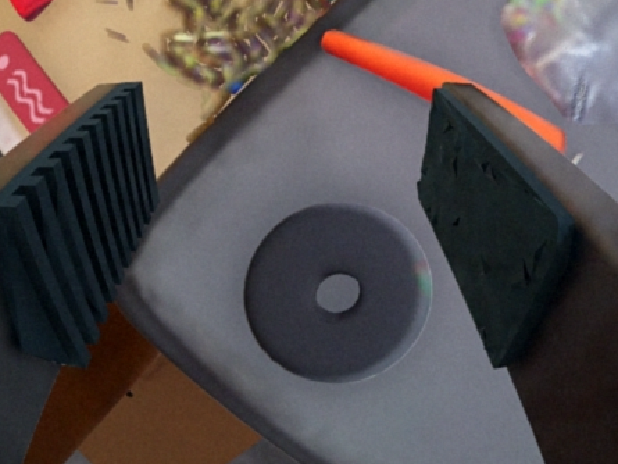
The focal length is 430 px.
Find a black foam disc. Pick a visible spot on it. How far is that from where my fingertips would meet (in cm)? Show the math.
Where the fingertips would meet: at (283, 143), depth ≈ 7.5 cm
Black foam disc: at (320, 238), depth ≈ 13.5 cm
Forward = object depth − fingertip depth = 13.5 − 7.5 = 6.0 cm
Right of the fingertips ≈ 0.9 cm
Down from the fingertips ≈ 2.6 cm
Total distance = √(forward² + right² + down²) = √(6.0² + 0.9² + 2.6²) = 6.6 cm
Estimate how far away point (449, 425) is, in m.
0.143
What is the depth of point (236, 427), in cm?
56.2
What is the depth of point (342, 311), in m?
0.145
